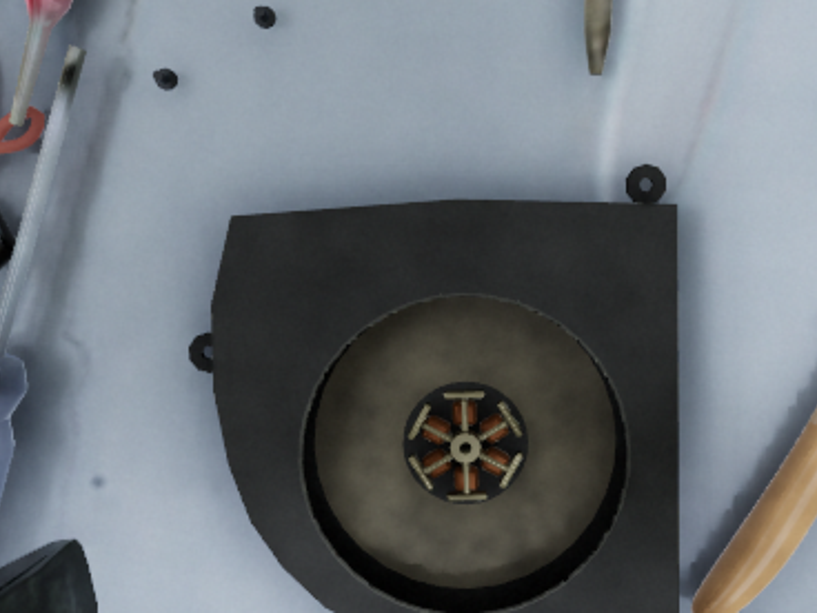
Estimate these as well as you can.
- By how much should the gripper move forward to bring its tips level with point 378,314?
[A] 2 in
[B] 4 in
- A
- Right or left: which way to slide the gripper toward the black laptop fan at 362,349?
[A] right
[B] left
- B
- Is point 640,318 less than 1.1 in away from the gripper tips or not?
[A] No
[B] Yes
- A
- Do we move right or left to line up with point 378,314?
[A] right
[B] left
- B
